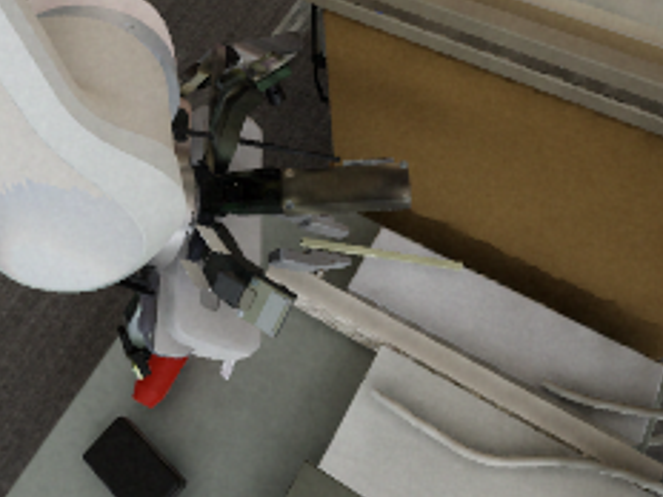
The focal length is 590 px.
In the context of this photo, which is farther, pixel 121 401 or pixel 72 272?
pixel 121 401

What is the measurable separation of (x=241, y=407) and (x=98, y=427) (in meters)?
0.146

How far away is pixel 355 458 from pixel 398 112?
0.962ft

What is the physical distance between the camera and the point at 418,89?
17.64 inches

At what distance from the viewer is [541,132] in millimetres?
422

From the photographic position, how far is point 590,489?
1.679 feet

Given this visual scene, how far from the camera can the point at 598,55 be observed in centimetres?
32.9

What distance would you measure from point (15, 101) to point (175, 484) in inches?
17.60

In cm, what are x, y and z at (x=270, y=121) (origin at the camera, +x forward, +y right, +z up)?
(124.5, -13.7, 28.0)

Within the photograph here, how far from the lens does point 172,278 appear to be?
1.379ft

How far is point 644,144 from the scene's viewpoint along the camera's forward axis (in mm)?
383

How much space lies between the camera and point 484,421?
20.94 inches

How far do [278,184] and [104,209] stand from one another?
0.186 metres

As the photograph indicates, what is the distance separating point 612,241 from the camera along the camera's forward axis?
1.639 ft

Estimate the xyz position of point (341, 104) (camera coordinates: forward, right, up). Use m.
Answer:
(0.522, 0.007, 0.132)

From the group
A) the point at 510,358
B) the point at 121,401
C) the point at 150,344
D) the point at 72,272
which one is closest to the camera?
the point at 72,272
